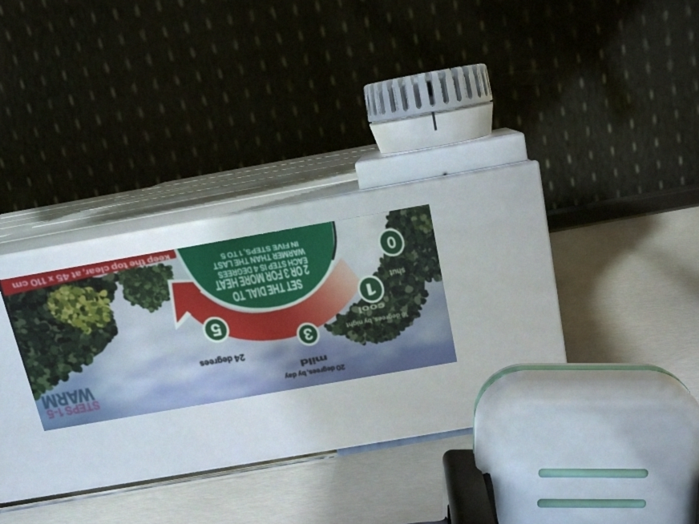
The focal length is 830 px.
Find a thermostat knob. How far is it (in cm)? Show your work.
Location: (388, 99)
Edges: (365, 103), (488, 81)
Size in pixels = sqrt((488 - 365)^2 + (103 - 81)^2) = 125 px
Physical size: about 5.8 cm
Depth = focal length * physical size / size in pixels = 830 * 5.8 / 125 = 38.5 cm
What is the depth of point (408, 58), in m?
0.924
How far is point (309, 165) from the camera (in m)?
0.645
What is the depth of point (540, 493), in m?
0.151
